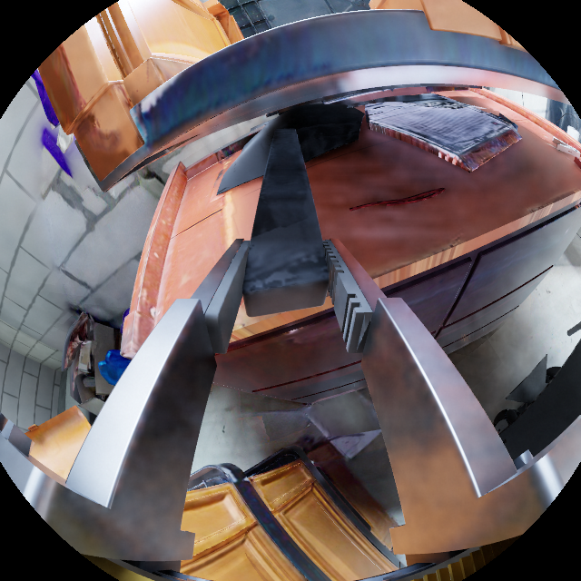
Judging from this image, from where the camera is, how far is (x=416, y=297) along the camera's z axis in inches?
7.70

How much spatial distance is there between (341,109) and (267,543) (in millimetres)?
585

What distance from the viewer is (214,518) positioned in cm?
12.2

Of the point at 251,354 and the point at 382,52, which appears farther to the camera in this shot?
the point at 251,354

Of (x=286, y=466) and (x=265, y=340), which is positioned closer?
(x=265, y=340)

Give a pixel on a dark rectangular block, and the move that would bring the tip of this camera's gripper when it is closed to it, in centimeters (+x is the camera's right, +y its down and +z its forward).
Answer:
[281, 276], offset (-0.1, 1.1, -1.9)

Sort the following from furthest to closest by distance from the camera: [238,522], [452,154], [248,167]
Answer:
[248,167]
[452,154]
[238,522]

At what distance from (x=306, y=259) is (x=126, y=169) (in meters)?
0.08

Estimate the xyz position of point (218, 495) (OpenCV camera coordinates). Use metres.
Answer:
(-0.069, 0.196, 0.153)

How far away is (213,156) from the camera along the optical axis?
0.38 m

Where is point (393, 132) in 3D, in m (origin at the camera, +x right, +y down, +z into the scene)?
(0.133, -0.203, 0.231)

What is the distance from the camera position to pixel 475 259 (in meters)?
0.17

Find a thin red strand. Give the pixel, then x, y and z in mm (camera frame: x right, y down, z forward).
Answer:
[439, 190], at (138, -93, 170)

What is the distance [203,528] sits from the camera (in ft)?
0.34

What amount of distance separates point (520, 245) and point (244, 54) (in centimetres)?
29.0

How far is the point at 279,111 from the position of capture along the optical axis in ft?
1.14

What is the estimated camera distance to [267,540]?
0.435 feet

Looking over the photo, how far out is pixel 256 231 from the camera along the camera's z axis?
94 mm

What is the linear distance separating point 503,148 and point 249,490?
0.51 m
